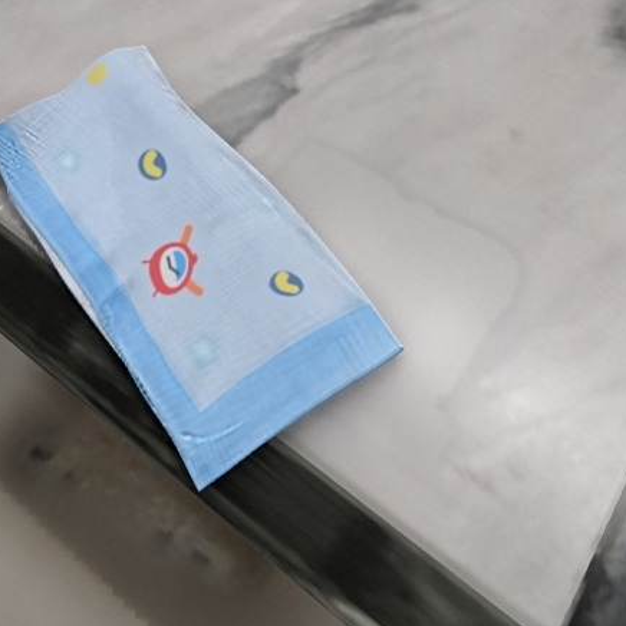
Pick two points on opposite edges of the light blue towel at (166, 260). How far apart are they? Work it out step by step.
Real size ≈ 13.2 cm
Endpoints: (94, 323), (263, 178)
Size in pixels = √((263 - 94)² + (323 - 178)²) = 223 px
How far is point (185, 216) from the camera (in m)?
0.243
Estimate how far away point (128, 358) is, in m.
0.221
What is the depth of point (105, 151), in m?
0.256
